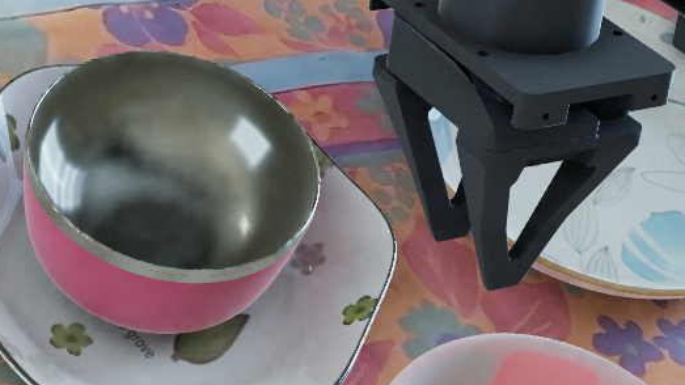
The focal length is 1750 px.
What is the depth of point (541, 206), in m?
0.636
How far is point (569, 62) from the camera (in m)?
0.587
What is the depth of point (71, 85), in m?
0.739
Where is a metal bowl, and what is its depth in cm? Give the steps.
Pixel: (125, 231)
Edges: (23, 192), (319, 192)
Size in the image = 319 - 23 = 296 px
Physical size: about 12.4 cm
Distance from the camera = focal length * physical size / size in the image = 1750 * 12.4 / 296 = 73.3 cm
